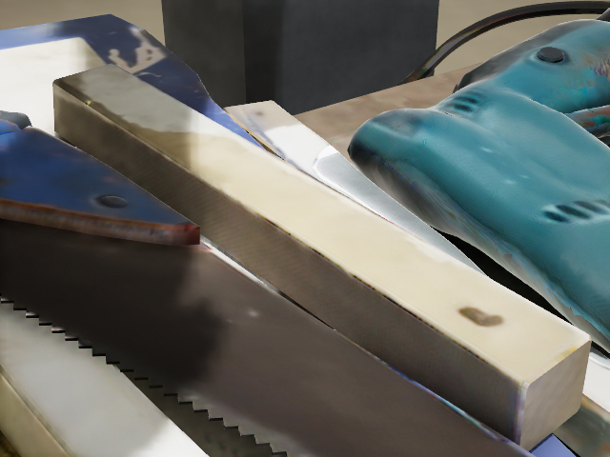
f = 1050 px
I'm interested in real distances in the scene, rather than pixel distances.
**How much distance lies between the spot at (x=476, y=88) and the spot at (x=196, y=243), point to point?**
17.9 cm

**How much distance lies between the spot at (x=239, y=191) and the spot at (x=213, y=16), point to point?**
35.1 cm

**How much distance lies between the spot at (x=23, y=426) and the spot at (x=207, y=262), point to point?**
8.3 cm

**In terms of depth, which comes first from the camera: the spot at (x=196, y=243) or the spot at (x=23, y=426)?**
the spot at (x=23, y=426)

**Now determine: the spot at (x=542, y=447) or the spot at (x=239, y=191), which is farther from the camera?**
the spot at (x=239, y=191)

